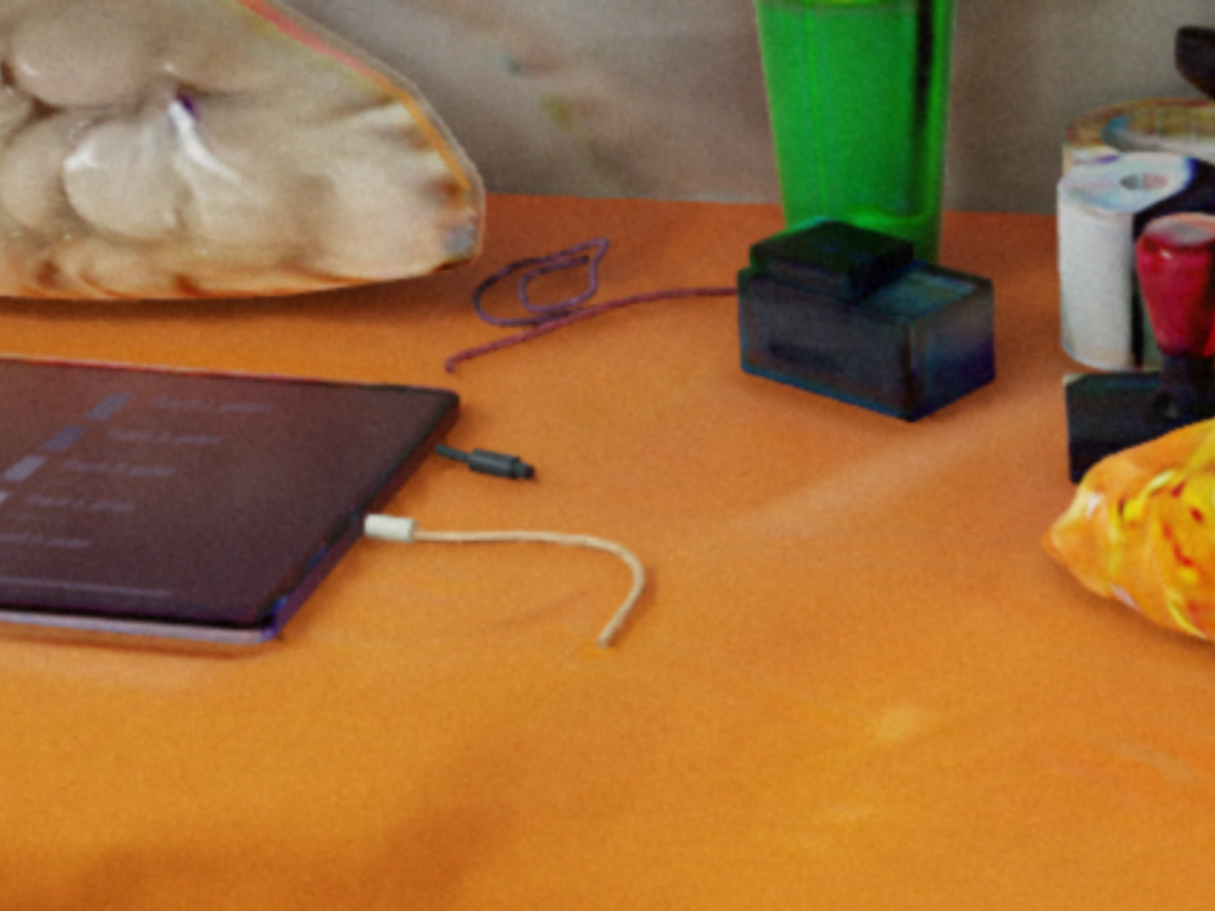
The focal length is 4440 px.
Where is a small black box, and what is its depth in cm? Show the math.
Position in the image: (831, 308)
Endpoints: (735, 278), (996, 357)
Apparent size = √((996 − 735)² + (357 − 278)²) = 273 px
Actual size ≈ 8.8 cm
Depth = focal length × actual size / apparent size = 4440 × 8.8 / 273 = 143.1 cm
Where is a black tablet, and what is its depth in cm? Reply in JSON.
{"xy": [196, 544], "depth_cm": 134.5}
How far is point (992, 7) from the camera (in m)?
1.55
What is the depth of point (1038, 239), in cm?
155.3
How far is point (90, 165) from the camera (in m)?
1.47
